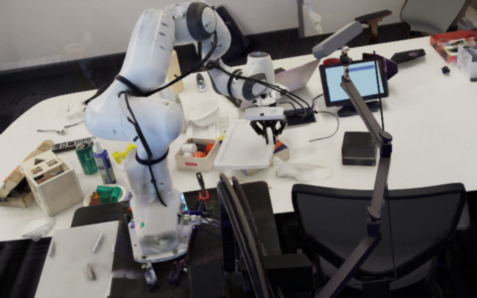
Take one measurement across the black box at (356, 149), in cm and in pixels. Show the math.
Real size ~ 12.2 cm
Opposite edges: (341, 149), (377, 149)
Size in the image = 377 - 341 = 36 px
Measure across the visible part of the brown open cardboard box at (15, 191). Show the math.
Real size ~ 12.7 cm
Opposite edges: (5, 181), (29, 204)
Size in the image = sqrt((29 - 5)**2 + (204 - 181)**2) = 33 px
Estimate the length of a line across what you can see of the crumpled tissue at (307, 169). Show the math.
Real size ~ 19.4 cm
Opposite edges: (275, 167), (330, 172)
Size in the image = sqrt((330 - 275)**2 + (172 - 167)**2) = 55 px
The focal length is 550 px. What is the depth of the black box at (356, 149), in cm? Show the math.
Depth = focal length * real size / size in the image = 550 * 12.2 / 36 = 186.4 cm
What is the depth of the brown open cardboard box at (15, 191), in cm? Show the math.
Depth = focal length * real size / size in the image = 550 * 12.7 / 33 = 211.7 cm
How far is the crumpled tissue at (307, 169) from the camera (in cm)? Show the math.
Depth = focal length * real size / size in the image = 550 * 19.4 / 55 = 194.0 cm
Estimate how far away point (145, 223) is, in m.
1.398
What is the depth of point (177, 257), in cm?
141.9
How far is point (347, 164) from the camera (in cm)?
195.3
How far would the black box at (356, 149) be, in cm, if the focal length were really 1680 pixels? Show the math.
Depth = focal length * real size / size in the image = 1680 * 12.2 / 36 = 569.3 cm
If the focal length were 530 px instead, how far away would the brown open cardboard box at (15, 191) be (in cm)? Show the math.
Depth = focal length * real size / size in the image = 530 * 12.7 / 33 = 204.0 cm
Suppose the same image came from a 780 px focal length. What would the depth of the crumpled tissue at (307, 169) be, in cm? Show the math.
Depth = focal length * real size / size in the image = 780 * 19.4 / 55 = 275.1 cm
